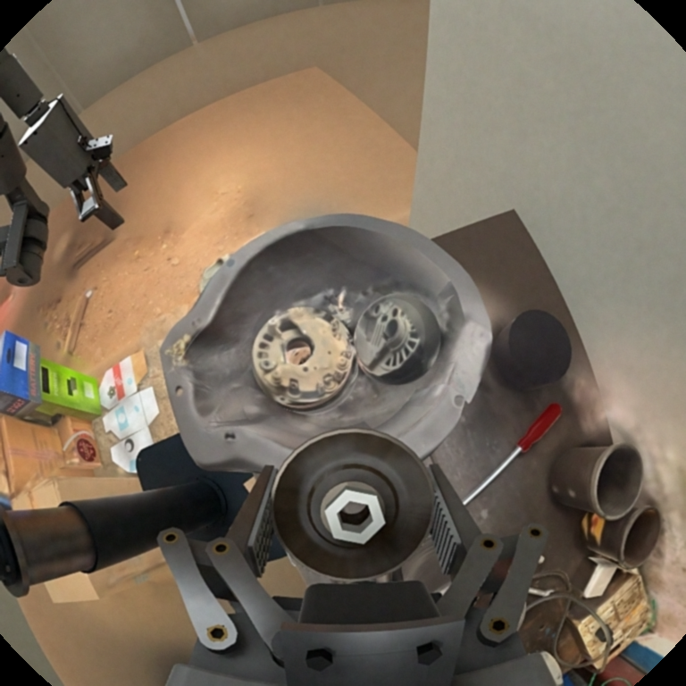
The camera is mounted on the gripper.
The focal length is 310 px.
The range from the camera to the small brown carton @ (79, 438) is 1135 millimetres.
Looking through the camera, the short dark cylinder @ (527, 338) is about 400 millimetres away.
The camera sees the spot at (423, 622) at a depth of 31 millimetres.
